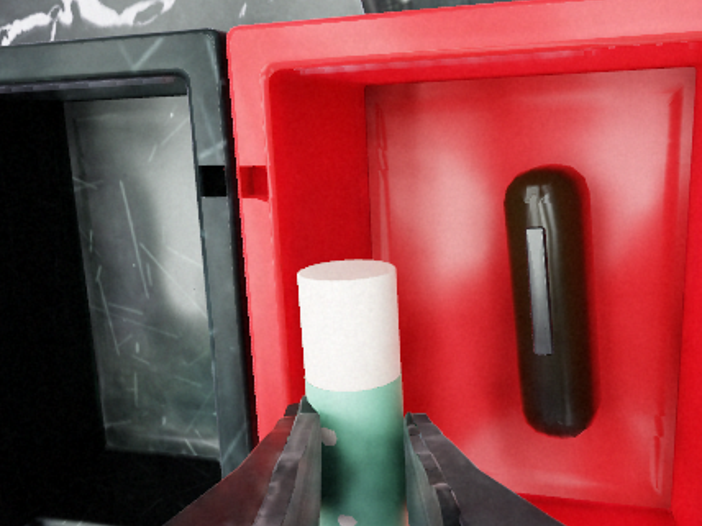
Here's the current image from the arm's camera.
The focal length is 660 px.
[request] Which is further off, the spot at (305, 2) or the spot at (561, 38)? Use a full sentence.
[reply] Between the spot at (305, 2) and the spot at (561, 38), the greater distance from the camera belongs to the spot at (305, 2).
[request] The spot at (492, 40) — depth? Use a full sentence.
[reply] The spot at (492, 40) is at a depth of 13.2 centimeters.
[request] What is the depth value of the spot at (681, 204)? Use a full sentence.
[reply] The distance between the lens and the spot at (681, 204) is 19.9 centimeters.
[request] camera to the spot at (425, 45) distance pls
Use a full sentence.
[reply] The photo places the spot at (425, 45) at a depth of 13.6 centimeters.
